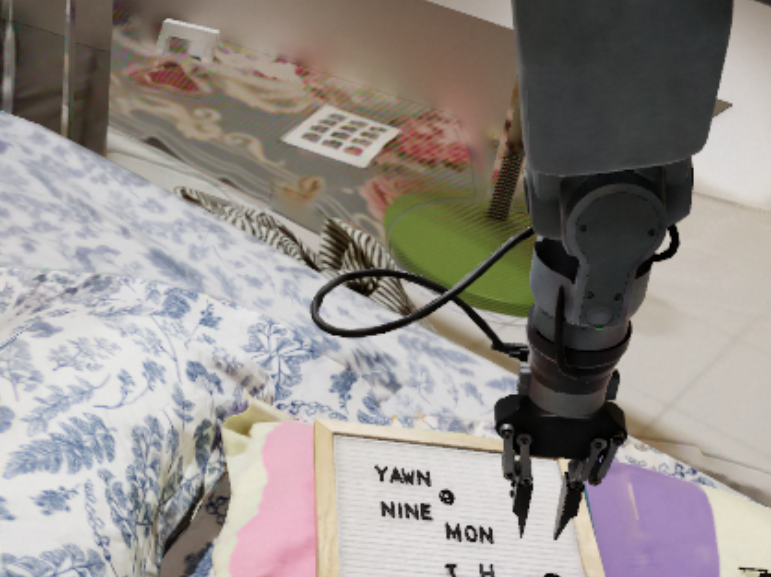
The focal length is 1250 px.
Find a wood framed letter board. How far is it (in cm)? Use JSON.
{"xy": [353, 541], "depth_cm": 96.8}
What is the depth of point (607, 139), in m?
0.633
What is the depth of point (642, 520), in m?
1.060
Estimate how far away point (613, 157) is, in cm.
65.2
